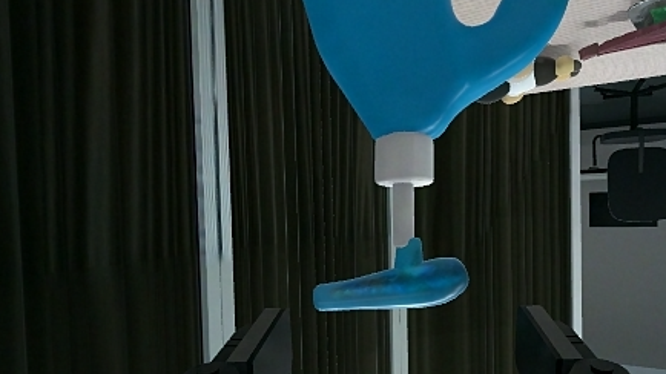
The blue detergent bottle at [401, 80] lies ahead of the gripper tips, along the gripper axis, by 0.063 m.
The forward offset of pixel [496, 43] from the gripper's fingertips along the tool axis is 0.069 m.
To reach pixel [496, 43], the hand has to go right.
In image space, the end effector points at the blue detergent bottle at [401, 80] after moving up.
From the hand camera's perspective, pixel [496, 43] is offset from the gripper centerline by 0.101 m up.
